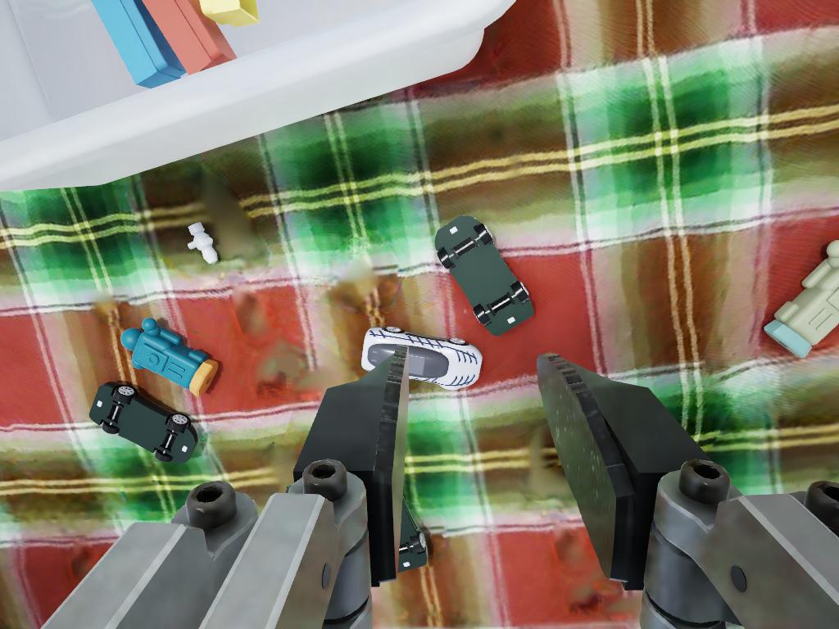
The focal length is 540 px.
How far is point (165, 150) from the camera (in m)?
0.244
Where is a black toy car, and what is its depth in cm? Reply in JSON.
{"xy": [469, 250], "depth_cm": 26.8}
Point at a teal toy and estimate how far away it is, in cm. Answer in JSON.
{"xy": [179, 365], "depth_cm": 29.9}
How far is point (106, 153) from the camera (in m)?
0.163
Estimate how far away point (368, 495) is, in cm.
7.5
